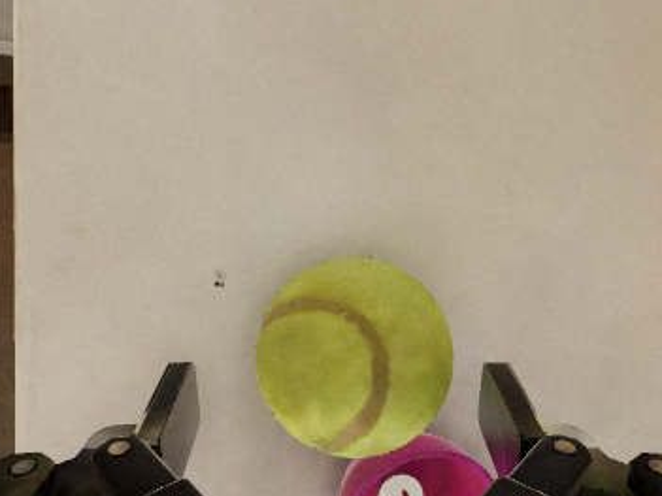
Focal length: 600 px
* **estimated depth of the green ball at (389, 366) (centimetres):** 16.3
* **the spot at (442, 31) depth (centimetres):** 21.5
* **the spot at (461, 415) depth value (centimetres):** 24.0
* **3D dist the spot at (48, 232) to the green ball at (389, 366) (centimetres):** 12.1
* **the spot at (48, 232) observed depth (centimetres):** 19.8
